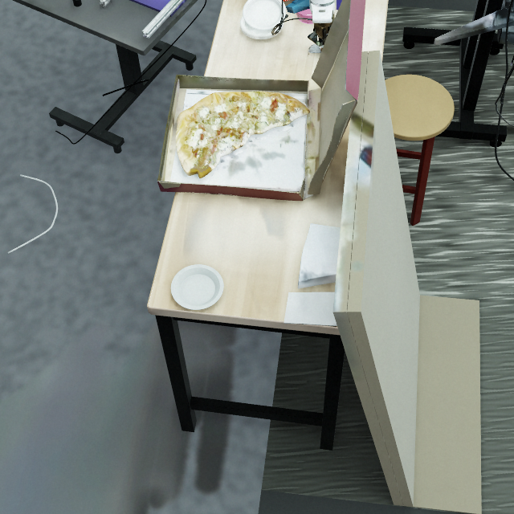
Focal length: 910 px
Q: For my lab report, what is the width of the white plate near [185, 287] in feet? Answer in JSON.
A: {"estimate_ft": 0.5}
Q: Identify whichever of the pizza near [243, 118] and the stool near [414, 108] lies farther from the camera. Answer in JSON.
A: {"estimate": "stool"}
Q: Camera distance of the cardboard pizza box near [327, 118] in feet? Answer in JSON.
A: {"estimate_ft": 9.4}
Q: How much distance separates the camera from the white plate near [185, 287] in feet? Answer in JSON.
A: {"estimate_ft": 8.7}
